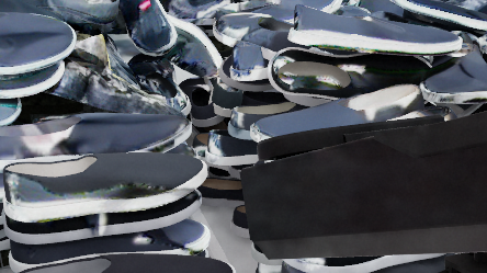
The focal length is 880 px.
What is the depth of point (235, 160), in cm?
157.7
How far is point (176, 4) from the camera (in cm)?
197.3
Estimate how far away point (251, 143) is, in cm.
157.5
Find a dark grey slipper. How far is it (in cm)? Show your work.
Location: (71, 188)
Edges: (4, 195), (207, 173)
Size in the image = √((207 - 4)² + (195 - 173)²) = 204 px
Physical size ≈ 25.6 cm
Depth = focal length · physical size / size in the image = 880 · 25.6 / 204 = 110.4 cm
